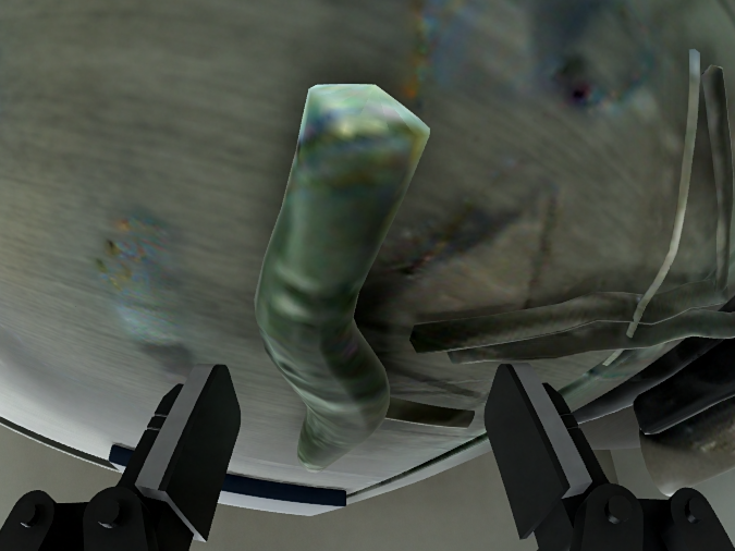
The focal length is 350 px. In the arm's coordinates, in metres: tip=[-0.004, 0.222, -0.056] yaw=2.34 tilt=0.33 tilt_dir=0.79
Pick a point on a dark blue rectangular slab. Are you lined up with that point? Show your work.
Dark blue rectangular slab: pixel (270, 492)
Going straight down, the gripper lands at: (362, 357)
Offset right in the image ≈ -0.065 m
Offset up in the image ≈ -0.176 m
Image right, in the arm's axes = (cos(yaw), sin(yaw)) = (cos(2.34), sin(2.34)) = (-0.696, 0.718)
Image up, in the arm's axes = (-sin(yaw), cos(yaw)) = (-0.718, -0.696)
Move = offset right · image right + offset up · image up = -0.065 · (-0.696, 0.718) + (-0.176) · (-0.718, -0.696) = (0.172, 0.076) m
Target = tip + move = (-0.004, 0.222) + (0.172, 0.076) = (0.168, 0.298) m
Length of the move = √(0.172² + 0.076²) = 0.188 m
Lined up (within 0.02 m)? 0.188 ≥ 0.02, so no
